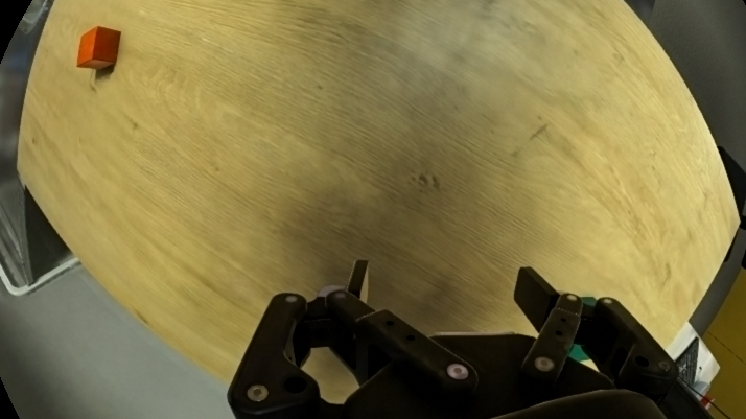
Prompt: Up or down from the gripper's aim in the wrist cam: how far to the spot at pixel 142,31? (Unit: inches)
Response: Up: 8.6 inches

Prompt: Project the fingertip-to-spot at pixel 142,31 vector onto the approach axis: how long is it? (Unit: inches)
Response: About 2.5 inches

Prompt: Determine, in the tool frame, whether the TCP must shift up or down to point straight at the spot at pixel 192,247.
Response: Down

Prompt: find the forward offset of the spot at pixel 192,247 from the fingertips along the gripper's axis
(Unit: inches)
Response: About 2.7 inches

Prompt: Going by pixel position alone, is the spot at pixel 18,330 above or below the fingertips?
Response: Below

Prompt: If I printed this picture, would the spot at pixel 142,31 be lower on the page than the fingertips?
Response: No

